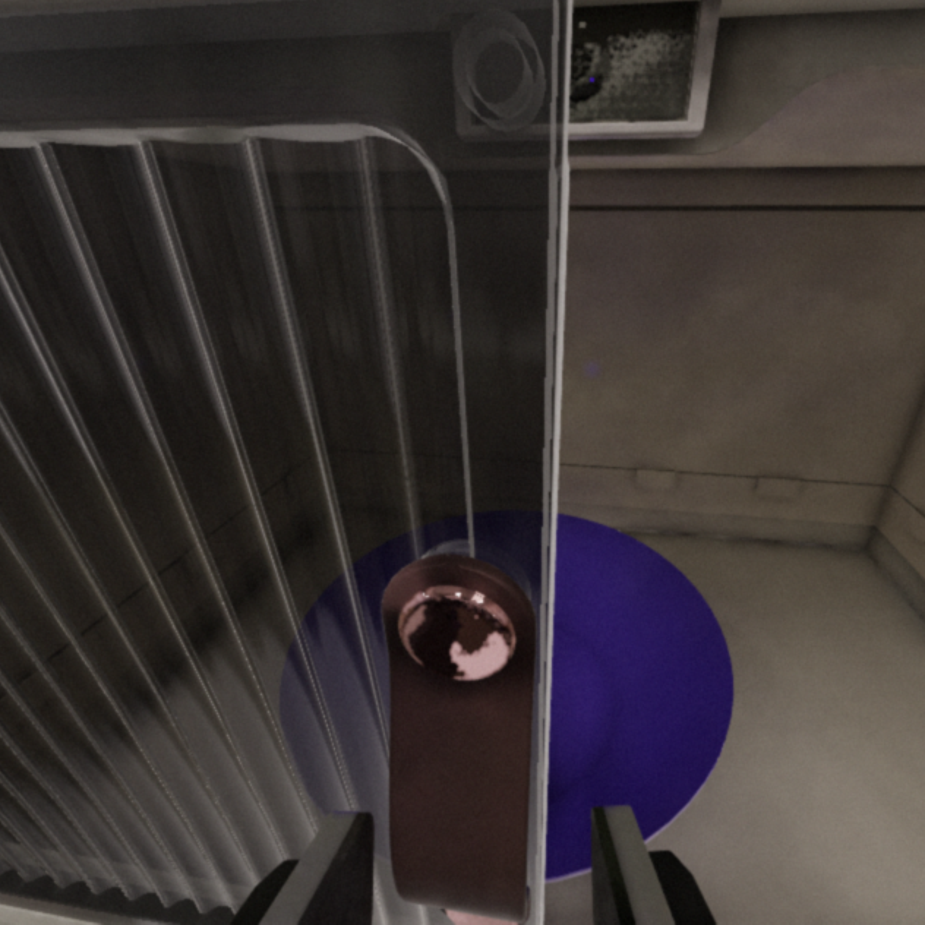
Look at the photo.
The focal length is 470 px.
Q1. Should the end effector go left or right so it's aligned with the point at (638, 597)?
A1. Right, judging by the image.

